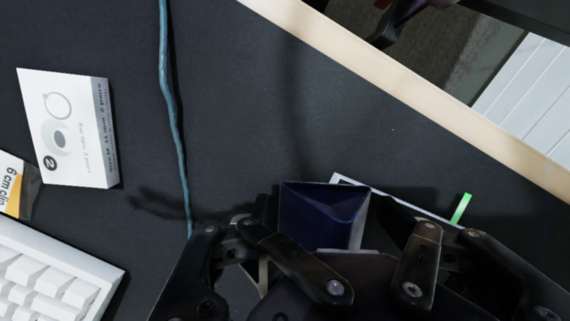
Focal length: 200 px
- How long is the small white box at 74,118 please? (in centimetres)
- Somewhere around 8.6 centimetres.
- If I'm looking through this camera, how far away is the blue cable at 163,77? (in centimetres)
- Around 14.3 centimetres.
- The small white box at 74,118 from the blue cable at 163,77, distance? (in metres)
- Approximately 0.075 metres.
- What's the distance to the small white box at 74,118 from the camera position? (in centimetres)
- Depth: 14.9 centimetres.
